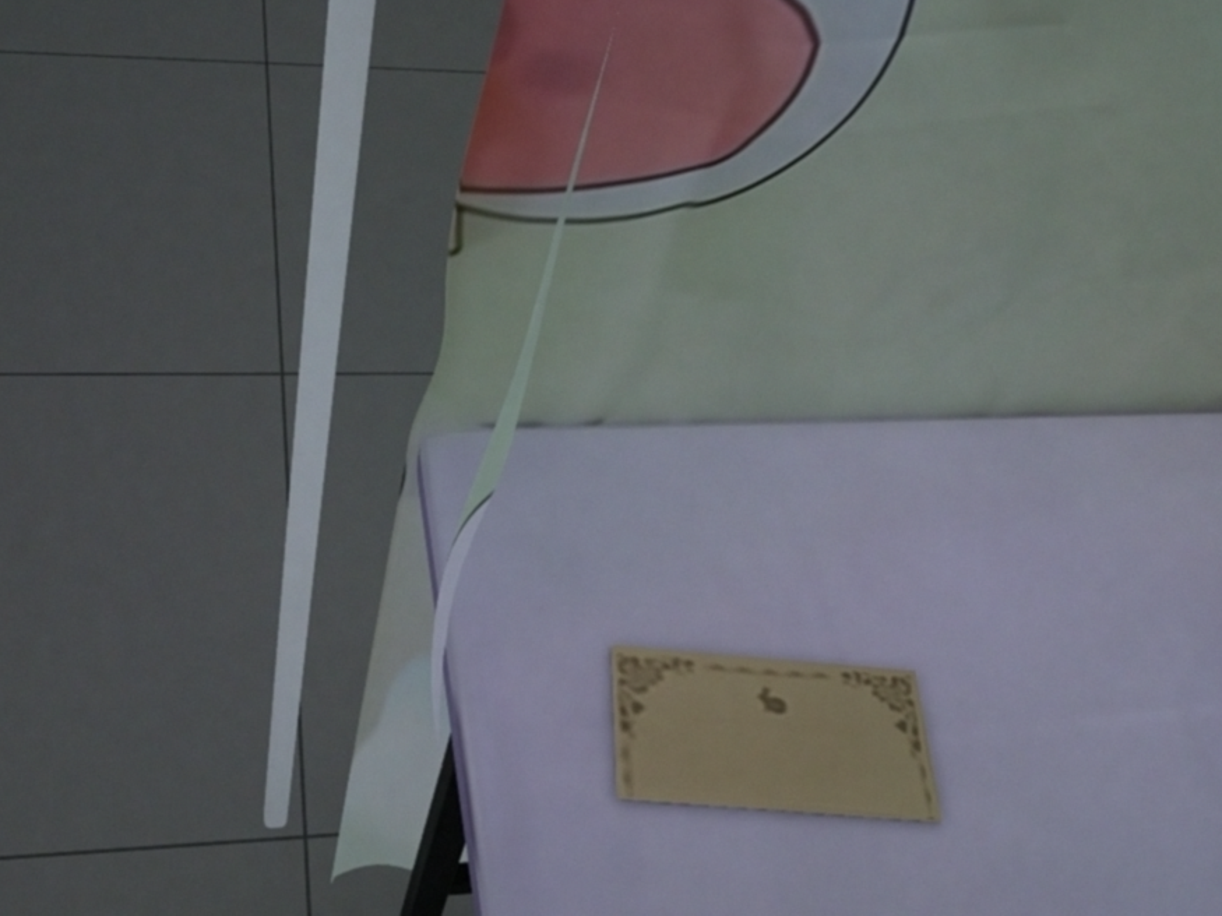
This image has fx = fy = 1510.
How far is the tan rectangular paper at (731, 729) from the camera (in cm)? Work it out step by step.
True span ≈ 17.8 cm
Edge pixels: (614, 721), (928, 744)
Apparent span = √((928 - 614)² + (744 - 721)²) = 315 px
Depth = focal length · true span / apparent span = 1510 · 17.8 / 315 = 85.3 cm
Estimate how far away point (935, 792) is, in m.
0.820
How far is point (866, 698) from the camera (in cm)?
85.0
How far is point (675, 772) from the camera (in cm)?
80.1
